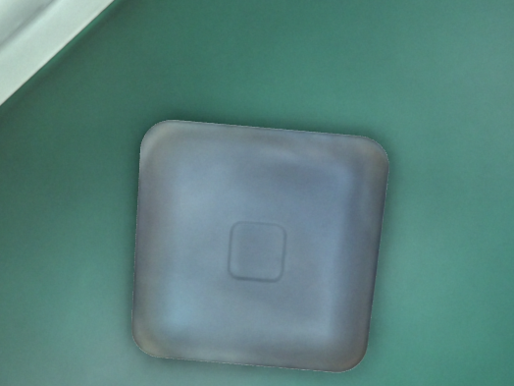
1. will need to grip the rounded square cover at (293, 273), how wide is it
7.4 cm
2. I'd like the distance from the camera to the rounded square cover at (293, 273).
22.0 cm
